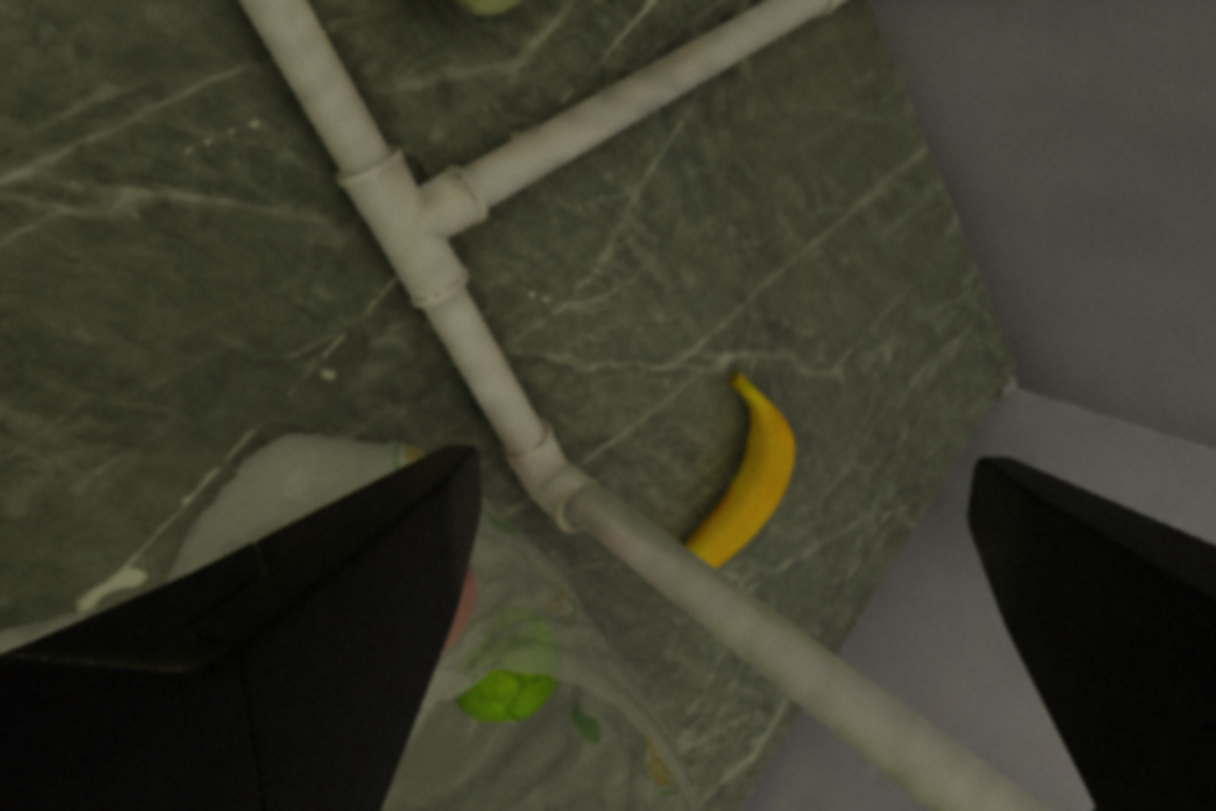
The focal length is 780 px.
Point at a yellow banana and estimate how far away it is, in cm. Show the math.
Pixel: (772, 455)
Edges: (723, 563), (768, 398)
Span in the image = √((768 - 723)² + (563 - 398)²) = 171 px
Physical span ≈ 12.7 cm
Distance = focal length · physical span / span in the image = 780 · 12.7 / 171 = 57.9 cm
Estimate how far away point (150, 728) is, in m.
0.047
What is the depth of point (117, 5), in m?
0.319
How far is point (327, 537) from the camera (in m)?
0.073
